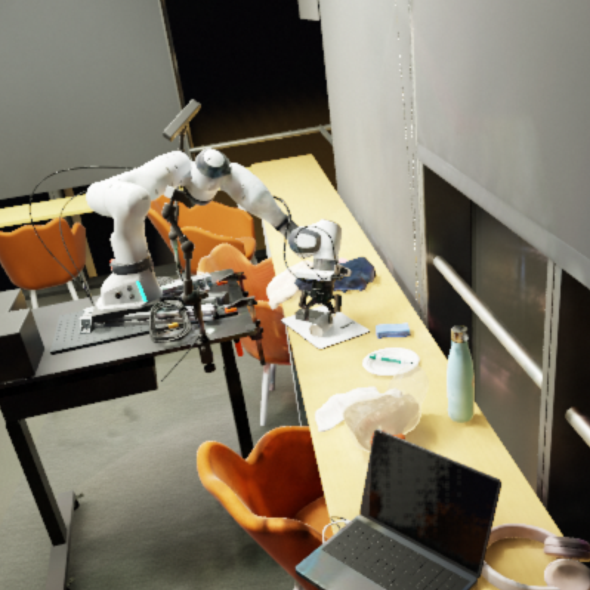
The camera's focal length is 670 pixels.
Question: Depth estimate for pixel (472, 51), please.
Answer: About 1.7 metres.

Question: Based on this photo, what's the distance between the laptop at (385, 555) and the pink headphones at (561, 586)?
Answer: It comes to 0.3 metres.

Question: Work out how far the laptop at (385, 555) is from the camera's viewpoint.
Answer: Estimated at 1.3 metres.

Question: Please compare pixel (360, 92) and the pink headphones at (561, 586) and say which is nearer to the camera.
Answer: The nearer one is the pink headphones at (561, 586).

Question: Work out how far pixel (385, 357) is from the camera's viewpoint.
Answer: Roughly 2.1 metres from the viewpoint.

